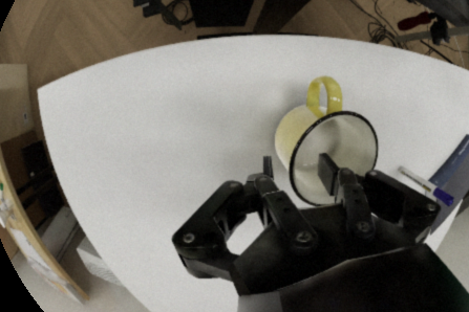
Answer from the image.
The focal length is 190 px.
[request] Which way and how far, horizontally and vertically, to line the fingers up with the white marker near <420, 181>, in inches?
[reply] 9.3 in to the right; 2.7 in down
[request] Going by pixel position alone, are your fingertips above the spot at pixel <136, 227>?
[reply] yes
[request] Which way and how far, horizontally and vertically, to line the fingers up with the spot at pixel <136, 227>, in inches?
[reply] 9.5 in to the left; 6.0 in down
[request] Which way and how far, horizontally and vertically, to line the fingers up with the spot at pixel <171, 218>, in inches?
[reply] 6.6 in to the left; 4.9 in down
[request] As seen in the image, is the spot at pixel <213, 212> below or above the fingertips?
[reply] below
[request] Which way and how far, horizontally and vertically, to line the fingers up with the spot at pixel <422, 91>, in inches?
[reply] 10.5 in to the right; 3.0 in up
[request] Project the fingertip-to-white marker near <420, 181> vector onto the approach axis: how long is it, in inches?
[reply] 2.0 in
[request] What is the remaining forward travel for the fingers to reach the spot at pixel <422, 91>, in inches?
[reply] 4.7 in
